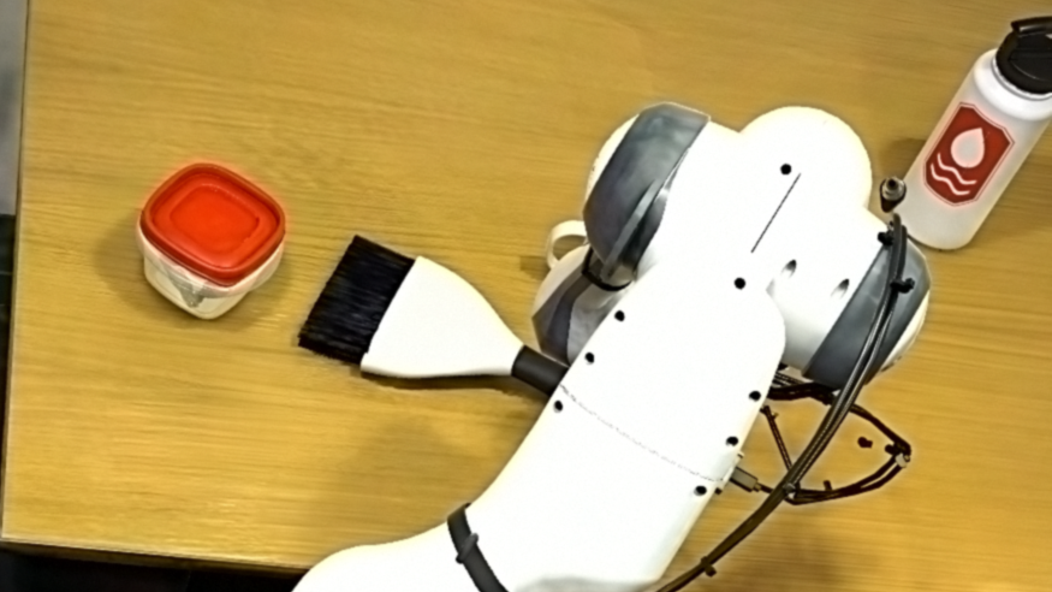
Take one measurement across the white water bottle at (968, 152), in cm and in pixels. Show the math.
Actual size ≈ 9.0 cm
Edge pixels: (934, 129), (1010, 180)
Apparent size = √((1010 − 934)² + (180 − 129)²) = 92 px
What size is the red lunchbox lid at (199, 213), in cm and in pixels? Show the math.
Actual size ≈ 11.5 cm
Edge pixels: (159, 186), (267, 259)
Apparent size = √((267 − 159)² + (259 − 186)²) = 130 px
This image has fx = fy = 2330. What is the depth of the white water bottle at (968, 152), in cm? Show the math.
Distance from the camera = focal length × actual size / apparent size = 2330 × 9.0 / 92 = 227.9 cm
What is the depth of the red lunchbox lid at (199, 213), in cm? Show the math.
Distance from the camera = focal length × actual size / apparent size = 2330 × 11.5 / 130 = 206.1 cm
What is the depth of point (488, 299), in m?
2.170
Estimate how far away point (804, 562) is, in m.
2.091
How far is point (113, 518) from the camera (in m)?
1.926
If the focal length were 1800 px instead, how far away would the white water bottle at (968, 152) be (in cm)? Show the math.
Distance from the camera = focal length × actual size / apparent size = 1800 × 9.0 / 92 = 176.1 cm
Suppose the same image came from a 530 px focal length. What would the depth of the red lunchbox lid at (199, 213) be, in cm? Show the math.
Distance from the camera = focal length × actual size / apparent size = 530 × 11.5 / 130 = 46.9 cm
